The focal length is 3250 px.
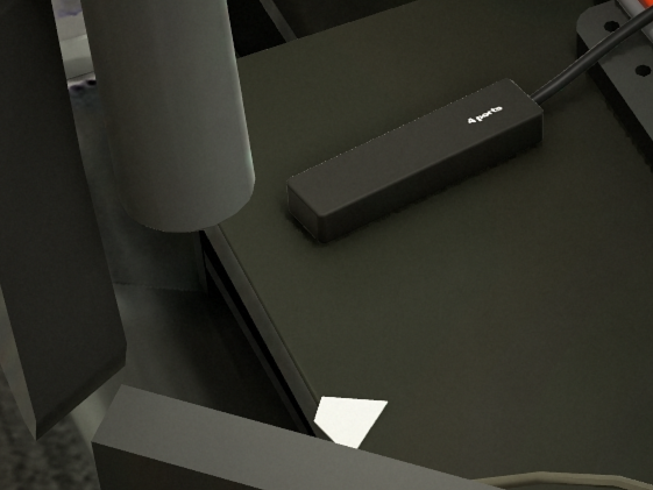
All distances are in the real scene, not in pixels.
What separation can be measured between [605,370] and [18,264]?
1.220 ft

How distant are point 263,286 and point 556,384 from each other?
110 mm

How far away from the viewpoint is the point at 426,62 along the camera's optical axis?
1.193 metres

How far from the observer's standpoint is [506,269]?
112.2 centimetres

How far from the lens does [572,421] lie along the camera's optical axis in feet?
3.527

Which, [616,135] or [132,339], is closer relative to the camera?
[616,135]

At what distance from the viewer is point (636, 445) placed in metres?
1.067

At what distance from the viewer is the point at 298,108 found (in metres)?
1.180

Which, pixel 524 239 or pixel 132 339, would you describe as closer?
pixel 524 239

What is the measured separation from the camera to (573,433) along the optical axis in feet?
3.516

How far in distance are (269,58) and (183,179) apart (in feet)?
1.517

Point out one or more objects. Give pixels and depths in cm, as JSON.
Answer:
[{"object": "black hub", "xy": [482, 143], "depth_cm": 114.4}]

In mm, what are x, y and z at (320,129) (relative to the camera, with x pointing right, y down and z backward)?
(-2, -42, -1172)

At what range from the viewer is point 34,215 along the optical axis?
0.756 meters

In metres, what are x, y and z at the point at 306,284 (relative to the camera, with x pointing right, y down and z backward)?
(-0.007, 0.014, -1.122)

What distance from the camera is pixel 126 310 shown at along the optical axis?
230.9cm

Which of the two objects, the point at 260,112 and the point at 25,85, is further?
the point at 260,112
